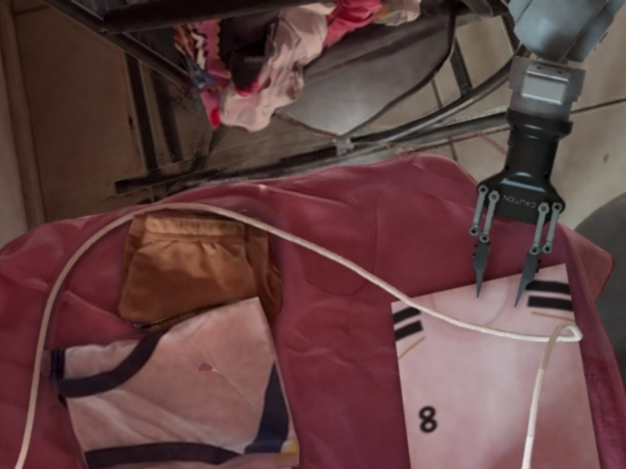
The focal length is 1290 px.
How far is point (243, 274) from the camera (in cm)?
137.1
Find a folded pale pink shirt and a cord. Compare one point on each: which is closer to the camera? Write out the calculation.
Folded pale pink shirt: pixel (147, 443), depth ≈ 132.8 cm
Cord: pixel (551, 340), depth ≈ 111.4 cm
Compare the depths: 111.4 < 132.8
Answer: cord
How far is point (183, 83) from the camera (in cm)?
174.7
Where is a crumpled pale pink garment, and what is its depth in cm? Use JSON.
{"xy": [307, 32], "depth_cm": 170.9}
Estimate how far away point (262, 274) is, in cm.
138.1
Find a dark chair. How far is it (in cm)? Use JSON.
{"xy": [377, 80], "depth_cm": 180.7}
